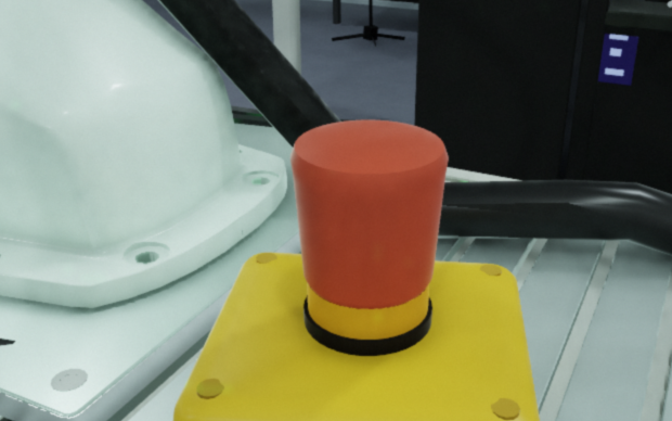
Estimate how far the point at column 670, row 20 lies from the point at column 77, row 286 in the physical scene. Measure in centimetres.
~113.9 cm
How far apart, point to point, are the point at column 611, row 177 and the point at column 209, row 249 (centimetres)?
~115.1 cm
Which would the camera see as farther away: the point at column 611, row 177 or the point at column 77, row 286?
The point at column 611, row 177
